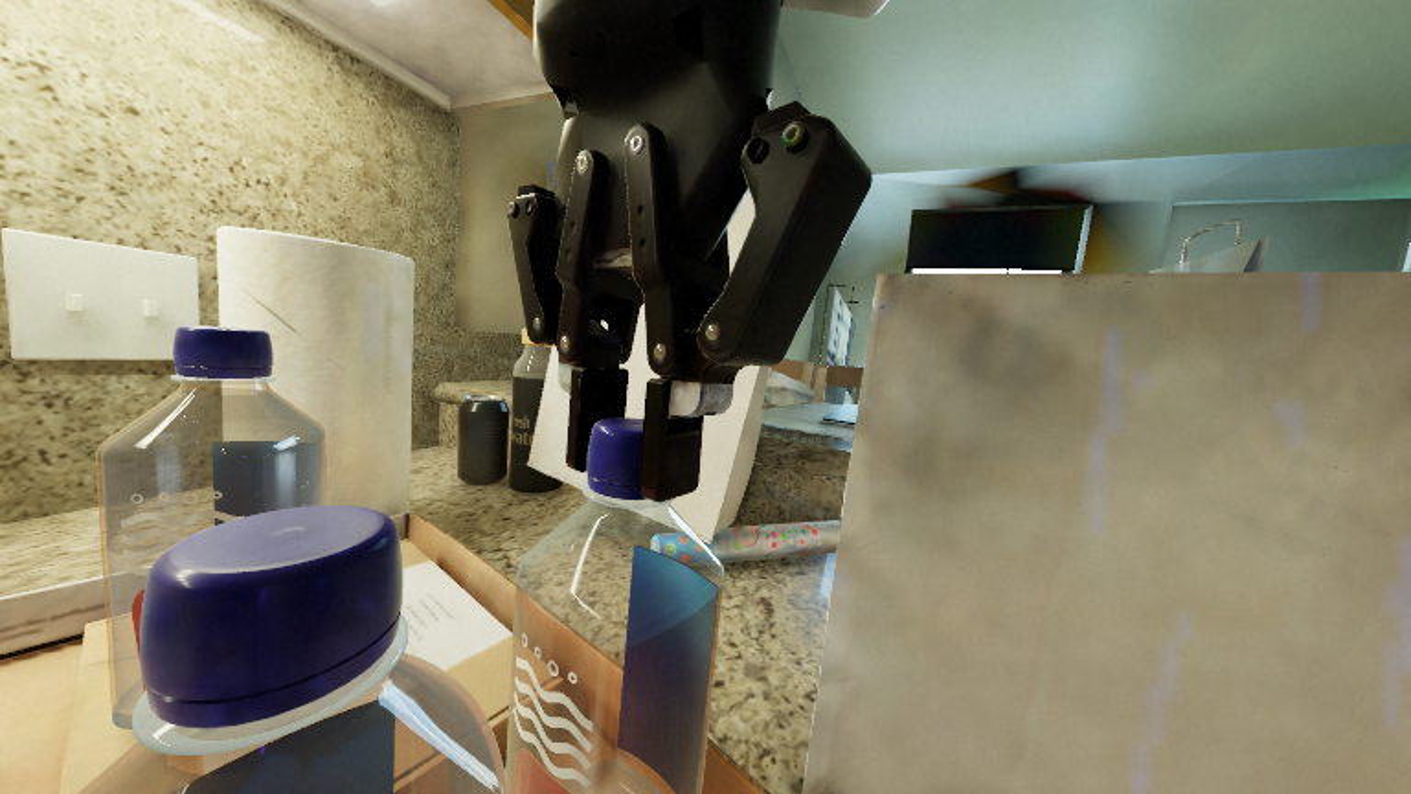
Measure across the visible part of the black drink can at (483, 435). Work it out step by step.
Actual span ≈ 12.4 cm
Endpoints: (483, 395), (483, 484)
Apparent span = 484 - 395 = 89 px
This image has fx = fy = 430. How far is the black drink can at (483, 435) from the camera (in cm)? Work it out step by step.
Distance = focal length · actual span / apparent span = 430 · 12.4 / 89 = 59.9 cm
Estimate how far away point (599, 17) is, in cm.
10.6
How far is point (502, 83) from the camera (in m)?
0.67
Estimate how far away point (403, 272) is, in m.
0.40
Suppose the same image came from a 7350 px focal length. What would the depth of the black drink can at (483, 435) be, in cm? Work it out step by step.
Distance = focal length · actual span / apparent span = 7350 · 12.4 / 89 = 1024.0 cm
